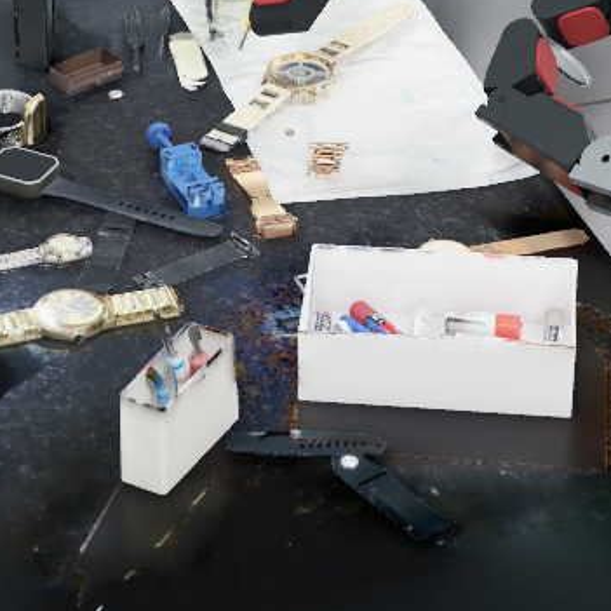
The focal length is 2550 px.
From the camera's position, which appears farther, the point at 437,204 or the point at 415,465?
the point at 437,204

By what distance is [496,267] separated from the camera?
5.372ft

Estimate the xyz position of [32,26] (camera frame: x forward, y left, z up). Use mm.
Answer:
(1917, 205, 208)

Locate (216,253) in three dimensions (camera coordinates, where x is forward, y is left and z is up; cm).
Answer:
(172.3, 6.0, 3.5)

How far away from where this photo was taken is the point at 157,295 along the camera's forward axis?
1.669 m

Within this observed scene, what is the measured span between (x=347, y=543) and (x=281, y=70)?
1.787 ft

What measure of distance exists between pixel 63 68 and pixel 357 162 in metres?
0.251

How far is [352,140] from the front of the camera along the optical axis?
72.73 inches

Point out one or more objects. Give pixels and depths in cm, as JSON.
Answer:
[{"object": "rose gold watch band", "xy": [281, 221], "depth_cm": 174.2}, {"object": "black smartwatch", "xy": [6, 171], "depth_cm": 178.5}, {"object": "gold wristwatch", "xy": [331, 49], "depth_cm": 193.6}]

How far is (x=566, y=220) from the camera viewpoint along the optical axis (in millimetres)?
1768

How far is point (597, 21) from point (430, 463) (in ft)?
1.137

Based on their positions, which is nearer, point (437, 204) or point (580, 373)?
point (580, 373)

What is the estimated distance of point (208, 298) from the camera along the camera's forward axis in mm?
1682

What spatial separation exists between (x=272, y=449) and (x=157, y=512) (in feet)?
0.288

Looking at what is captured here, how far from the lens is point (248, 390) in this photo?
1597 millimetres

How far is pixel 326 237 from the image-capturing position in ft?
5.727

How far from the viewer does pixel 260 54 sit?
1.951 meters
